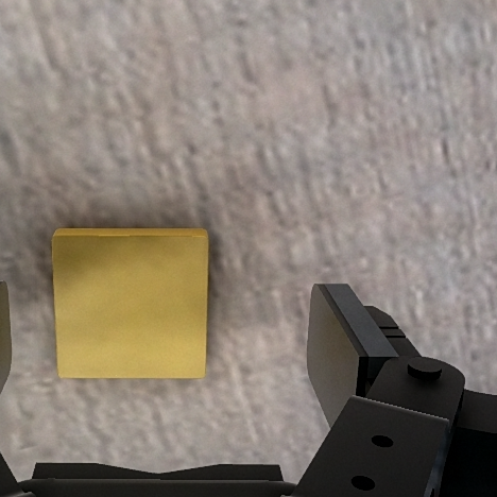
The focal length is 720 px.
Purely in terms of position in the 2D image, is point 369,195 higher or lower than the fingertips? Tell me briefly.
Point 369,195 is higher in the 2D image.
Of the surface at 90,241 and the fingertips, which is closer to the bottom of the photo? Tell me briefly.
The fingertips are nearer the bottom of the photo than the surface at 90,241.
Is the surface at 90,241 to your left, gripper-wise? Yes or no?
yes
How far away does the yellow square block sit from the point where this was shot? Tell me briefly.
Looks like 16.5 centimetres.
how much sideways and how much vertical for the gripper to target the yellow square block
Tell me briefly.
Just 0.5 centimetres left and 0.7 centimetres up.
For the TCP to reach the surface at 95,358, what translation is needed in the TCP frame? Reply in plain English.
1.5 centimetres left, 1.4 centimetres down and 1.1 centimetres forward in the hand's frame.
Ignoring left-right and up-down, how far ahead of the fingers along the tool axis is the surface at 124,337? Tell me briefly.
1.1 centimetres forward.
